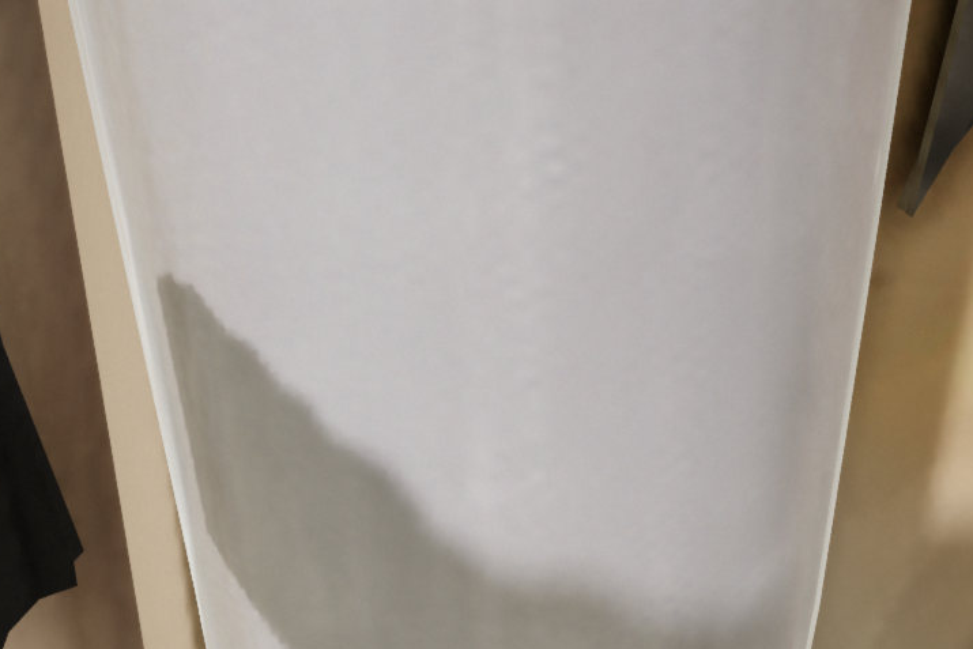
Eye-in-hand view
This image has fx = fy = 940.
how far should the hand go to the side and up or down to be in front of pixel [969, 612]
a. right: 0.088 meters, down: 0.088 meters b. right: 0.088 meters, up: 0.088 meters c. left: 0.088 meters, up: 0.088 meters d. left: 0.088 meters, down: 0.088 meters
a

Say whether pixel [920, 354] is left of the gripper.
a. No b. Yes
a

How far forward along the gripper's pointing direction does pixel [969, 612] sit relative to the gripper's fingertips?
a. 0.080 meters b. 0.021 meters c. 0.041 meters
a

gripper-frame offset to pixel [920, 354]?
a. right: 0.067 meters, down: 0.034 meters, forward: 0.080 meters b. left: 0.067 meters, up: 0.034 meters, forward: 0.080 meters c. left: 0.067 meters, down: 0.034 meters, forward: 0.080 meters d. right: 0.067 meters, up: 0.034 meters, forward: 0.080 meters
a

